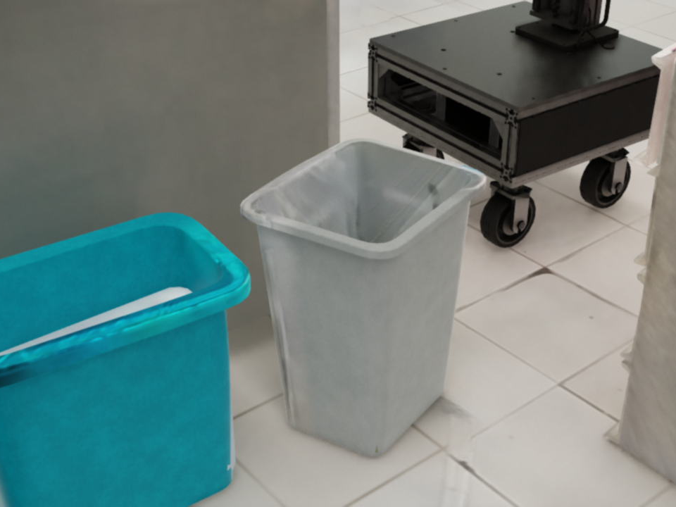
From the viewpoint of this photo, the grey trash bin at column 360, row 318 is 5.3 ft away.
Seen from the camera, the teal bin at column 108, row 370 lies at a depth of 4.7 ft.
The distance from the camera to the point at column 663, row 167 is 5.0 ft.
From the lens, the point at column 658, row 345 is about 5.4 ft away.
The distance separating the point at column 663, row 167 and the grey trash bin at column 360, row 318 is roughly 1.7 ft.
